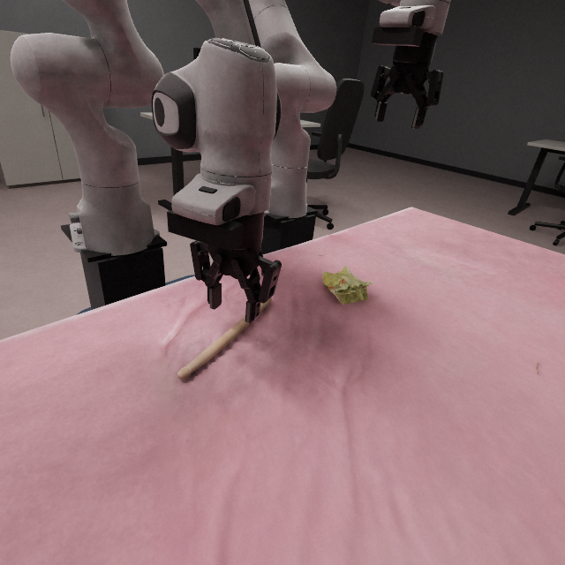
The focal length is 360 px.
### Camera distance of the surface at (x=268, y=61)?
384 millimetres

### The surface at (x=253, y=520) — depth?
343 millimetres

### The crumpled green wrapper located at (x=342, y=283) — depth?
702 millimetres

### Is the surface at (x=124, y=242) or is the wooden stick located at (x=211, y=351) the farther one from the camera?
the surface at (x=124, y=242)

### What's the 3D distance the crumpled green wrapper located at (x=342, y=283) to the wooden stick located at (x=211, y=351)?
298 millimetres

